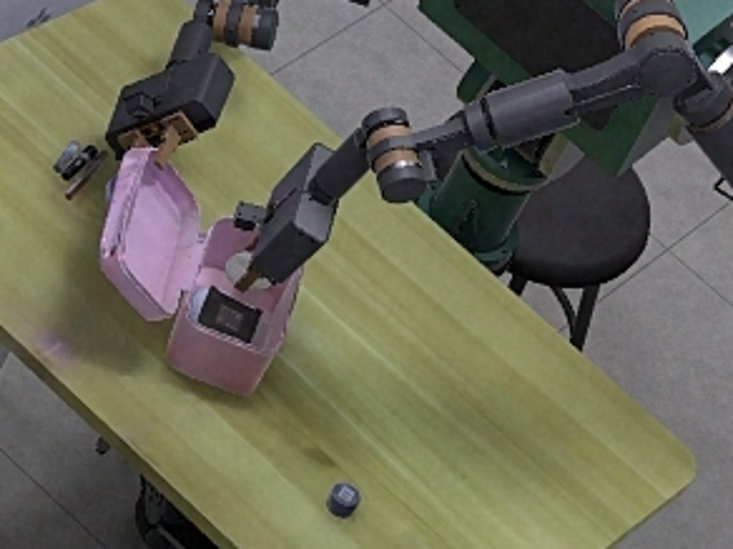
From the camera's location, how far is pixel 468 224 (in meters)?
4.744

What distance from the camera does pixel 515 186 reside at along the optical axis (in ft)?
15.337

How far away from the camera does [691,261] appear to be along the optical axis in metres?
5.965

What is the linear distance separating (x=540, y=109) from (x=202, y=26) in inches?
22.86

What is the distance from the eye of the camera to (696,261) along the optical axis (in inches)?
235.02

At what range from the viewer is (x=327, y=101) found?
19.387 ft

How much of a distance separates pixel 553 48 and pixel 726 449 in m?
1.398

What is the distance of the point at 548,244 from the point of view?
5.178m

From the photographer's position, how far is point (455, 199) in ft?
15.540

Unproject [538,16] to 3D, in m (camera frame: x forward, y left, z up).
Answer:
(4.450, -0.198, 0.297)

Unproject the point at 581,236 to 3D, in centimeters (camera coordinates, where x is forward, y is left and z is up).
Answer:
(521.0, -28.9, 5.1)

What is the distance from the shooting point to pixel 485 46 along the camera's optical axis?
4.538 metres

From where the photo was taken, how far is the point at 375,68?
5.998m

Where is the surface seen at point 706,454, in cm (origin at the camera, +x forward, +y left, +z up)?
(569.7, -50.1, -26.6)
